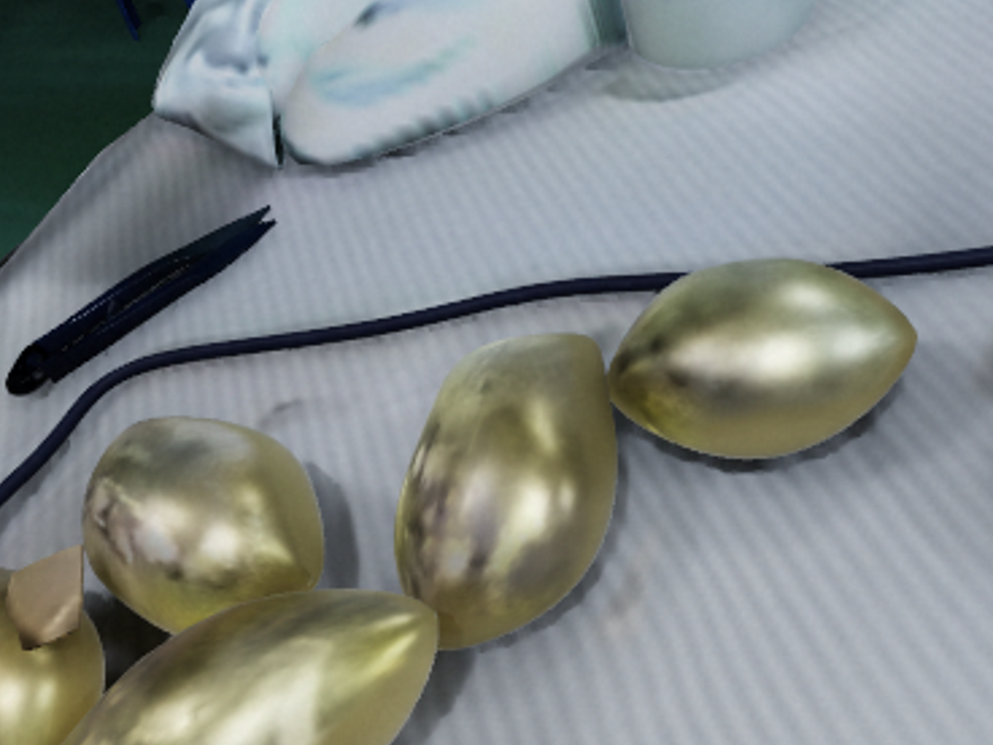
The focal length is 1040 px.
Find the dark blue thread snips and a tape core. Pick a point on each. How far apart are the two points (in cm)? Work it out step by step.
Dark blue thread snips: at (111, 306), depth ≈ 39.3 cm
Tape core: at (689, 17), depth ≈ 39.7 cm
Offset in the image plane ≈ 24.4 cm
Depth offset = 39.7 - 39.3 = 0.4 cm
Total distance = √(offset in the image plane² + depth offset²) = √(24.4² + 0.4²) = 24.4 cm
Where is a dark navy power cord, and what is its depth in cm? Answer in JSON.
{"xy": [416, 317], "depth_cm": 34.4}
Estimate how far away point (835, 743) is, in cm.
21.9
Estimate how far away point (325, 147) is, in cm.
42.5
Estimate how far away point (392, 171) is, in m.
0.42
